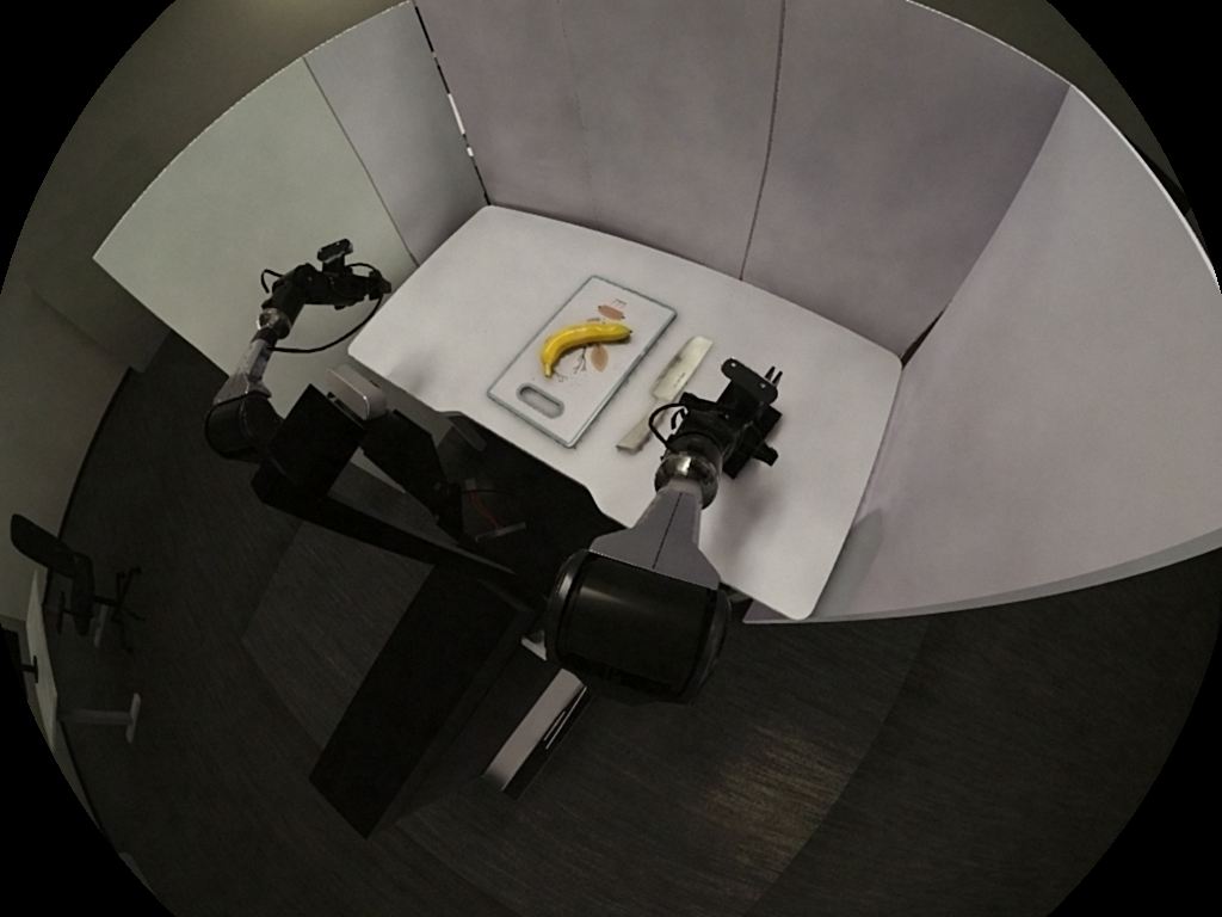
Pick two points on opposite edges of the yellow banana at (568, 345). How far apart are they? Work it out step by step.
True span ≈ 15.4 cm
Edge pixels: (542, 360), (612, 323)
Span in pixels = sqrt((612 - 542)^2 + (360 - 323)^2) = 79 px
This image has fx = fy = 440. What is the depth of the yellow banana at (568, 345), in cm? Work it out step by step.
Distance from the camera = focal length * true span / span in pixels = 440 * 15.4 / 79 = 85.8 cm
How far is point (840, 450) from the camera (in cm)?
71.5
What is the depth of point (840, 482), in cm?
69.4
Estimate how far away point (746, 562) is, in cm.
66.8
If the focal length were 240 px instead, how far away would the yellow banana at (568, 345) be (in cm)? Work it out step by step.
Distance from the camera = focal length * true span / span in pixels = 240 * 15.4 / 79 = 46.8 cm
